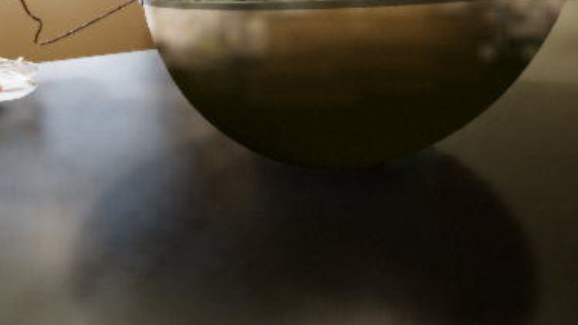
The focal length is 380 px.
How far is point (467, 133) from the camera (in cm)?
15.7
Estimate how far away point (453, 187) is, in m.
0.121
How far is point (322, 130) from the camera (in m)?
0.091
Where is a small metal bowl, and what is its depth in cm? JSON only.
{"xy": [295, 39], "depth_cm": 7.6}
